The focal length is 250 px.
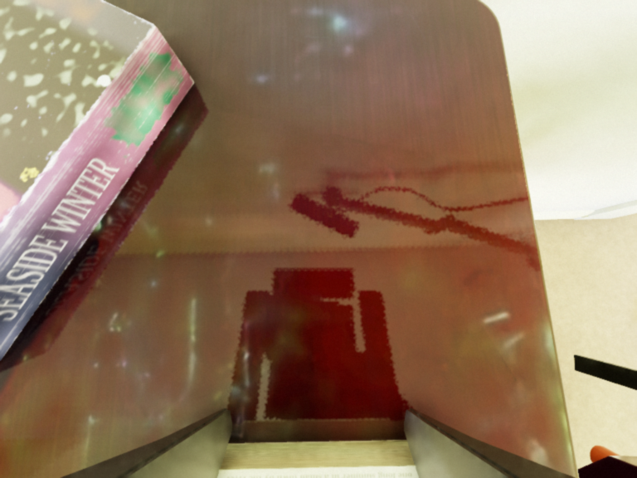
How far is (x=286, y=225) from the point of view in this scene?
0.414 ft

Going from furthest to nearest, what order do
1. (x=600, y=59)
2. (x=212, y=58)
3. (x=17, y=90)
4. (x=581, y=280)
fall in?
(x=581, y=280) → (x=600, y=59) → (x=212, y=58) → (x=17, y=90)

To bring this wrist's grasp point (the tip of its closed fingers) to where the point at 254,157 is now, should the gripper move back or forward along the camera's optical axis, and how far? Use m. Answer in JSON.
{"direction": "forward", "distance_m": 0.026}

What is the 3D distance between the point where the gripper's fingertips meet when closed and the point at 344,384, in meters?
0.017

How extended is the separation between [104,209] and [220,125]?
7.1 cm

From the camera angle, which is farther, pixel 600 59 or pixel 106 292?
pixel 600 59

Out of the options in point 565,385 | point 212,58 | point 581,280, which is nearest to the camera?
point 212,58

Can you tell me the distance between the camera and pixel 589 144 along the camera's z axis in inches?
16.62

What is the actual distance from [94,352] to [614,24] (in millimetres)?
441

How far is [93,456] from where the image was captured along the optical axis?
0.108 m

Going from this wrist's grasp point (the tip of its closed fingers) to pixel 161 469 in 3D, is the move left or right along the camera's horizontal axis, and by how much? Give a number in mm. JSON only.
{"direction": "left", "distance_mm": 38}

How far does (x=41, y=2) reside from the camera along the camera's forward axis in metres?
0.112

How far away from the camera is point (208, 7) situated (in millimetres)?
147

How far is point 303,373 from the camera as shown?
11.5 cm

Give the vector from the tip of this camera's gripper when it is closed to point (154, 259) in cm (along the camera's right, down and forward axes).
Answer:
(-7.9, -6.5, 1.6)

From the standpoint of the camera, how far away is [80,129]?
0.338ft

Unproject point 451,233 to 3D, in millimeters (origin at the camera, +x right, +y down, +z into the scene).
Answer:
(66, -3, 127)

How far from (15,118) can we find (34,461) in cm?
14.3

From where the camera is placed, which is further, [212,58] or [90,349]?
[212,58]

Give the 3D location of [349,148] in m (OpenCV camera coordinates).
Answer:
(0.016, -0.048, 0.134)

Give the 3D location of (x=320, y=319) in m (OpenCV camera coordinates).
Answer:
(0.001, 0.037, 0.119)

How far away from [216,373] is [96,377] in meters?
0.053

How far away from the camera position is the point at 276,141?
13.4 centimetres

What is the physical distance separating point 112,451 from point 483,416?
0.531ft

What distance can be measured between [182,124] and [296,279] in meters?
0.102

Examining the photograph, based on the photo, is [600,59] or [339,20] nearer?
[339,20]

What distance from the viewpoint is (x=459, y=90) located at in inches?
5.53
